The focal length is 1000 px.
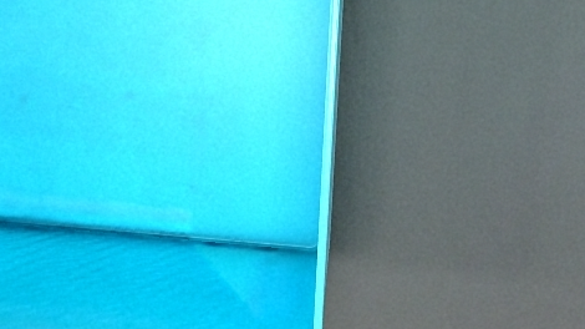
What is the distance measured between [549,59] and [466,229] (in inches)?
3.64

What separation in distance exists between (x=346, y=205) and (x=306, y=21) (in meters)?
0.091

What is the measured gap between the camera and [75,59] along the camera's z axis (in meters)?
0.484

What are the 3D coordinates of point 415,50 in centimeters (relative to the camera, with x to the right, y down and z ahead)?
(5.6, -5.3, 46.0)

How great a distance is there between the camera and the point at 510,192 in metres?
0.473

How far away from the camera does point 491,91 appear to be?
46.0 cm

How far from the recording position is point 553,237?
0.477 meters

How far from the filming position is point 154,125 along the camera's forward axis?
1.601ft

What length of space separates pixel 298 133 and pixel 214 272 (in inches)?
2.98

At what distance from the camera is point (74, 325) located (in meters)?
0.430

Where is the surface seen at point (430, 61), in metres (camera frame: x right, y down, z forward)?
(0.064, -0.048, 0.460)

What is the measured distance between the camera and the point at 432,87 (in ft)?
1.521

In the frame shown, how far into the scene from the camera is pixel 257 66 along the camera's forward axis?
18.55 inches

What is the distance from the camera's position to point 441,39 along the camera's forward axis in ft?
1.497

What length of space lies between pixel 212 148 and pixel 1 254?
109mm

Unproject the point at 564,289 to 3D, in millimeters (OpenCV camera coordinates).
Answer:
(135, 62, 484)
